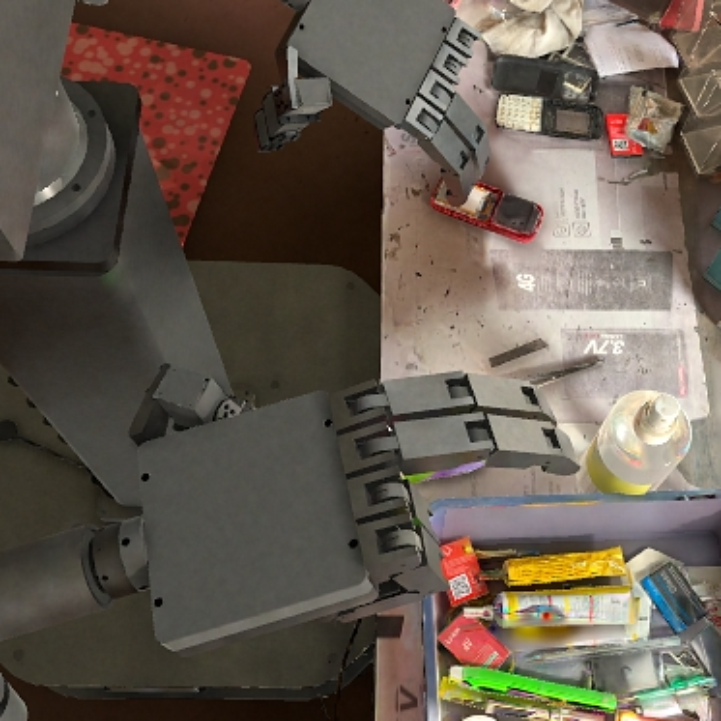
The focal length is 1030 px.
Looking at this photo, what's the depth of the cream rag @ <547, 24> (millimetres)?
Estimated at 1107 millimeters.

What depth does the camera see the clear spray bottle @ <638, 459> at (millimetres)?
About 800 millimeters.

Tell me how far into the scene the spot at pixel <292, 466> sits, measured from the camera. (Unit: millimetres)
Approximately 608 millimeters.

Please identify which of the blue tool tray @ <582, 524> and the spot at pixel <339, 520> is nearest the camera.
The spot at pixel <339, 520> is closer.

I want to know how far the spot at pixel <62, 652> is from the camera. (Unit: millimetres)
1261 millimeters from the camera.

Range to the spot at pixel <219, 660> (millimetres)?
Its depth is about 1253 millimeters.

